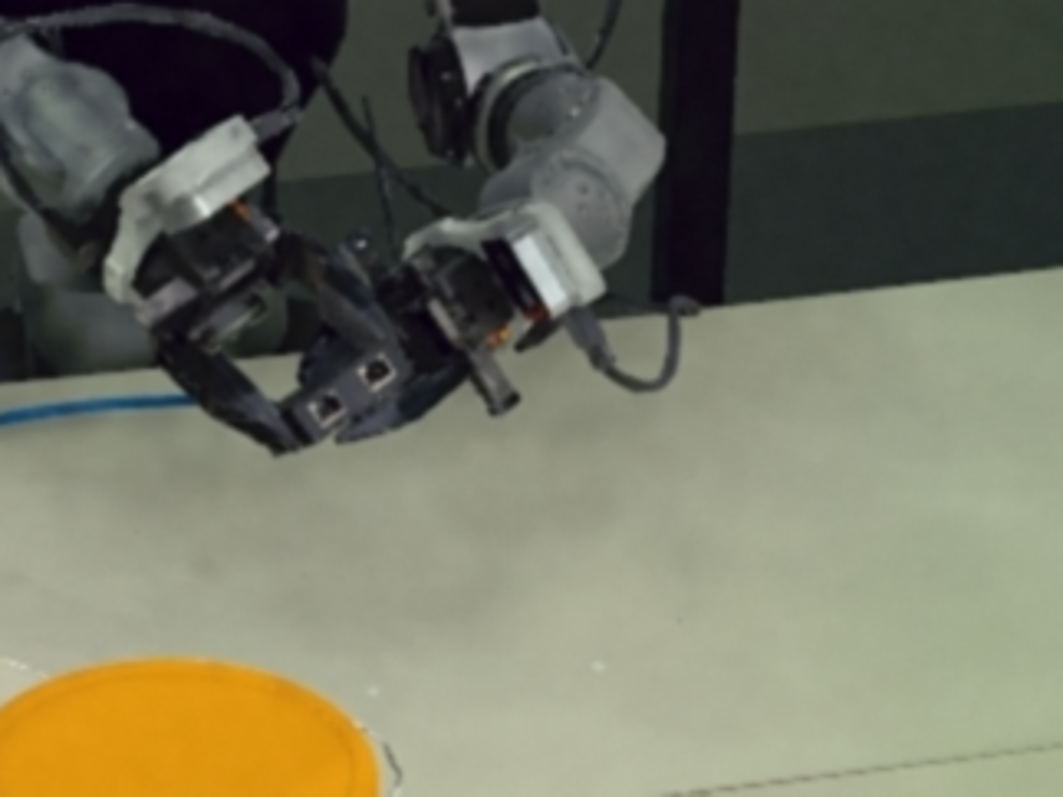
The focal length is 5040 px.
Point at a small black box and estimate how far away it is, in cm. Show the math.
Position in the image: (317, 403)
Opposite edges: (289, 428), (400, 349)
Apparent size = sqrt((400 - 289)^2 + (428 - 349)^2) = 136 px
Actual size ≈ 5.9 cm
Depth = focal length * actual size / apparent size = 5040 * 5.9 / 136 = 218.6 cm
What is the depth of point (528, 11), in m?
2.43
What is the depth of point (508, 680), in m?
2.10
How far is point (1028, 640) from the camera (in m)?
2.13
